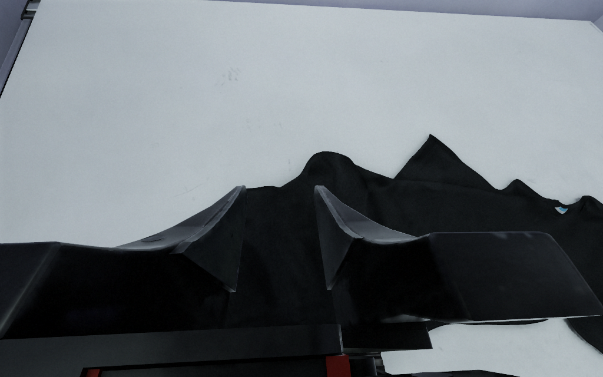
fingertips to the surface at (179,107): 22.5 centimeters
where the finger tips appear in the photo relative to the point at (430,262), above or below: above
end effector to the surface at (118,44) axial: 27.0 centimeters
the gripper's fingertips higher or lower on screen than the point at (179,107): lower
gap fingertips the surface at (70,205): 22.4 centimeters
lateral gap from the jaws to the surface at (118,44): 22.7 centimeters to the left
